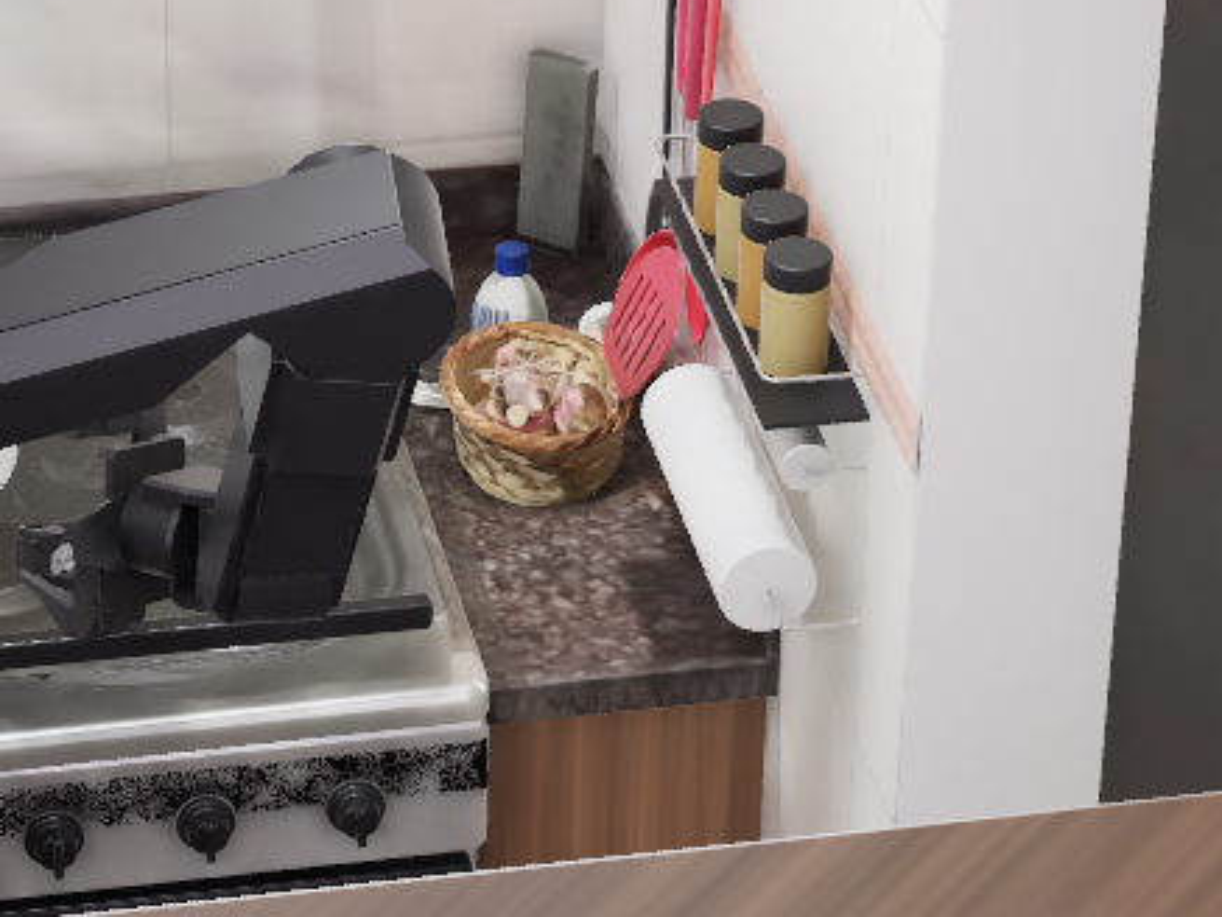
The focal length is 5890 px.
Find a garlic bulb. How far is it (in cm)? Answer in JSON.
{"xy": [518, 381], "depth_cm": 404.1}
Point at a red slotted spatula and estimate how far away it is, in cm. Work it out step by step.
Pixel: (661, 261)
Opposite edges: (618, 394), (667, 246)
Size in pixels = sqrt((667 - 618)^2 + (394 - 246)^2) = 156 px
True size: about 10.7 cm
Depth = focal length * true size / size in pixels = 5890 * 10.7 / 156 = 404.0 cm
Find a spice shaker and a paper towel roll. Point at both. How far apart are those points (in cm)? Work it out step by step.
Spice shaker: at (787, 308), depth: about 356.8 cm
Paper towel roll: at (700, 479), depth: about 373.3 cm
Offset in the image plane: about 12.0 cm
Depth offset = 373.3 - 356.8 = 16.5 cm
Total distance = sqrt(offset in the image plane^2 + depth offset^2) = sqrt(12.0^2 + 16.5^2) = 20.4 cm
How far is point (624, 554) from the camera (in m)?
3.983
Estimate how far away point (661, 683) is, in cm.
386.8
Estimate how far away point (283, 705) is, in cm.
376.5
